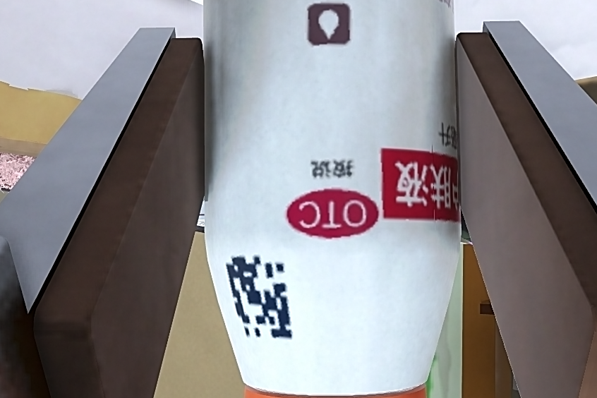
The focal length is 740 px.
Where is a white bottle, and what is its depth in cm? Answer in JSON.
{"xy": [356, 197], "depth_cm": 6.8}
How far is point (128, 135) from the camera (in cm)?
5.8
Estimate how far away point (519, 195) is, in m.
0.053
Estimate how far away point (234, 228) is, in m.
0.072
